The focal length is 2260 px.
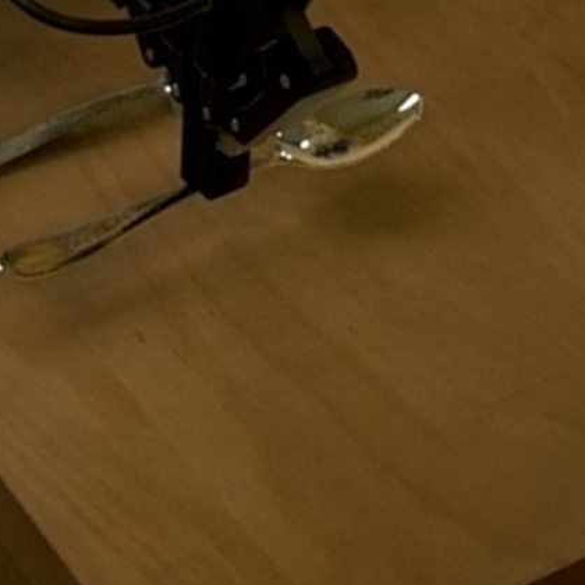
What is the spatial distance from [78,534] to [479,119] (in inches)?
11.44

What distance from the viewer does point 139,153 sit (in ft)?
3.080

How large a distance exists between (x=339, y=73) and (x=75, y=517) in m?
0.181

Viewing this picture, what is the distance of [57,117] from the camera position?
0.941 meters

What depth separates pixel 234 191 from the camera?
88.9 cm

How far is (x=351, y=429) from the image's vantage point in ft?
2.693

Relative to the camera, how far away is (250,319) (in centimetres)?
86.3

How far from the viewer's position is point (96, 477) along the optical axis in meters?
0.797

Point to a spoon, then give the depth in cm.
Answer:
(382, 112), 93.4 cm

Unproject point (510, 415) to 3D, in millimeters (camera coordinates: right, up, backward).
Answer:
(79, -45, -830)

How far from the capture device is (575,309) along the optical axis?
34.49 inches

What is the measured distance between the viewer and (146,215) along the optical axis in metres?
0.873

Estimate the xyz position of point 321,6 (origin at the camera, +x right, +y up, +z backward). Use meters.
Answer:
(0.013, 0.130, -1.027)
